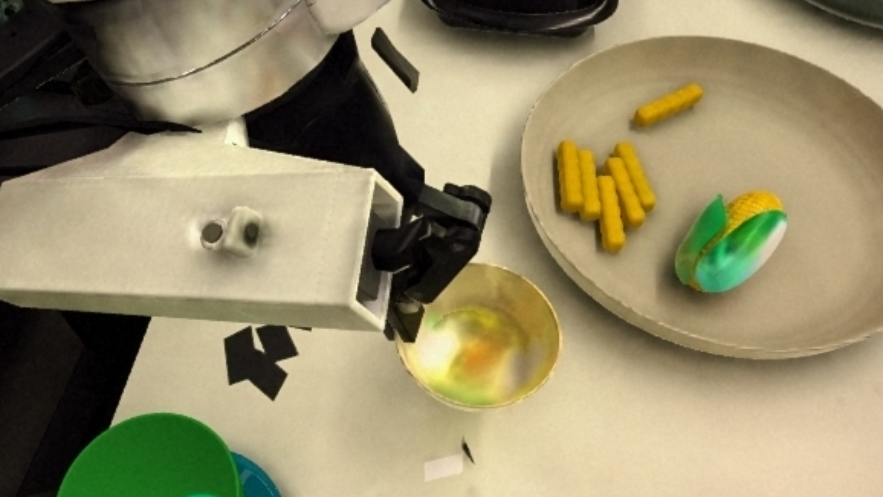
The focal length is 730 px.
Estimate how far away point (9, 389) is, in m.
1.261
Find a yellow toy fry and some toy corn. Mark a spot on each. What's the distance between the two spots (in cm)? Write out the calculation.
Yellow toy fry: at (691, 97), depth: about 51.4 cm
Toy corn: at (761, 217), depth: about 41.5 cm
Difference in the image plane: about 9.1 cm
Depth difference = 51.4 - 41.5 = 9.9 cm
Straight-line distance = sqrt(difference in the image plane^2 + depth difference^2) = sqrt(9.1^2 + 9.9^2) = 13.4 cm
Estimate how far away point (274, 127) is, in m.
0.228
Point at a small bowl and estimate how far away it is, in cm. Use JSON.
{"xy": [515, 332], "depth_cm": 39.1}
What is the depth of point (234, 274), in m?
0.178
